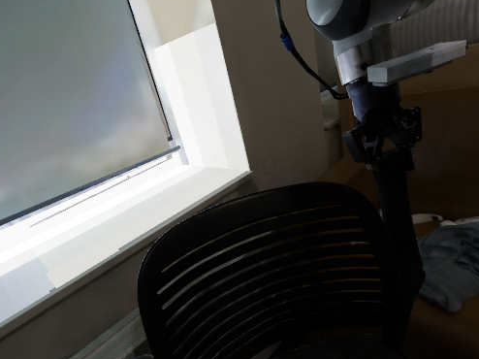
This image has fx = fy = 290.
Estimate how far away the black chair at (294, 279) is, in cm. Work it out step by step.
True size ≈ 53.3 cm
Edge pixels: (137, 279), (424, 279)
Apparent size = 424 - 137 = 287 px
Distance from the camera = focal length · true size / apparent size = 290 · 53.3 / 287 = 53.9 cm
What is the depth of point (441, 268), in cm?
76.7
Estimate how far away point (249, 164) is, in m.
1.04
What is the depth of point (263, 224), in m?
0.56
